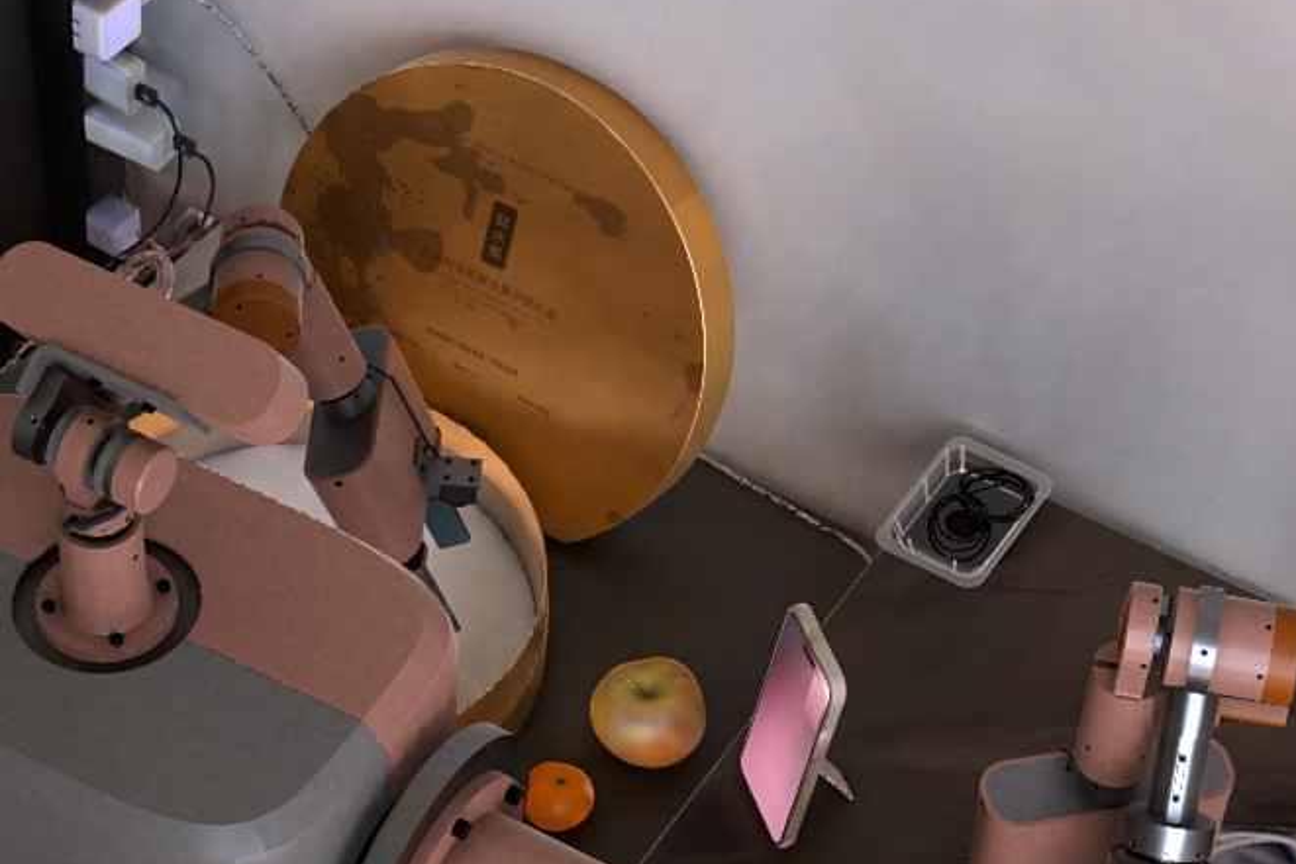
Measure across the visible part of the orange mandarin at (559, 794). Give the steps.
True size ≈ 4.5 cm
Opposite edges: (555, 830), (564, 764)
Size in the image = √((564 - 555)² + (830 - 764)²) = 67 px
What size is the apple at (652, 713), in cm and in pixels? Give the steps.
True size ≈ 7.7 cm
Opposite edges: (590, 713), (705, 713)
Size in the image = 705 - 590 = 115 px
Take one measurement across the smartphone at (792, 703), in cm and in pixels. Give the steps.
True size ≈ 13.9 cm
Opposite edges: (787, 613), (799, 828)
Size in the image = √((799 - 787)² + (828 - 613)²) = 215 px
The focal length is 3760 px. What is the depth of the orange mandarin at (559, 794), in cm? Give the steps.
Distance from the camera = focal length · true size / size in the image = 3760 · 4.5 / 67 = 252.5 cm
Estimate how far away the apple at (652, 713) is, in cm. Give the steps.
Distance from the camera = focal length · true size / size in the image = 3760 · 7.7 / 115 = 251.8 cm
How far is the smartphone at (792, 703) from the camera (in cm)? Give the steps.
Distance from the camera = focal length · true size / size in the image = 3760 · 13.9 / 215 = 243.1 cm
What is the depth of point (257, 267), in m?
2.238
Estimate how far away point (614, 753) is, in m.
2.523
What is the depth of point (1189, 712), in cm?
203.5
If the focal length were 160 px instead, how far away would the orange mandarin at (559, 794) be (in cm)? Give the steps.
Distance from the camera = focal length · true size / size in the image = 160 · 4.5 / 67 = 10.7 cm
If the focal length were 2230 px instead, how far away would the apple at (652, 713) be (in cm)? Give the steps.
Distance from the camera = focal length · true size / size in the image = 2230 · 7.7 / 115 = 149.3 cm
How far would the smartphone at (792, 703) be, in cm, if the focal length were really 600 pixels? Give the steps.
Distance from the camera = focal length · true size / size in the image = 600 · 13.9 / 215 = 38.8 cm
